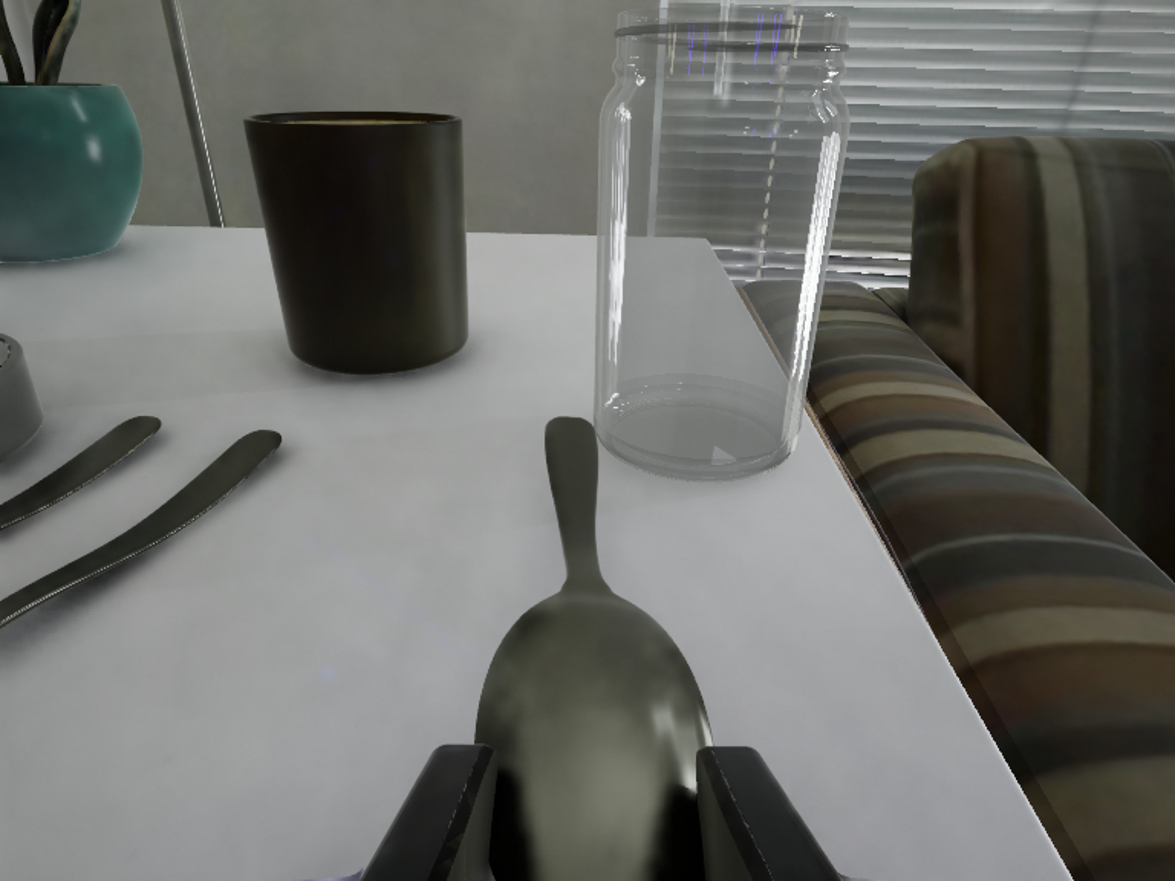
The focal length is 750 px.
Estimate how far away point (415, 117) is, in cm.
35.2
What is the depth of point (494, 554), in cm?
21.2
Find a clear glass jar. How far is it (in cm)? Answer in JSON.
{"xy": [670, 395], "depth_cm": 23.3}
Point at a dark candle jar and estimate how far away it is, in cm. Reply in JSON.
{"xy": [360, 279], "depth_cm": 30.5}
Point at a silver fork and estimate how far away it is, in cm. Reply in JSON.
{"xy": [173, 511], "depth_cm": 22.5}
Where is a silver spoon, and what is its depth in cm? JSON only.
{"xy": [602, 713], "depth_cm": 9.4}
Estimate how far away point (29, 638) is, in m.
0.18
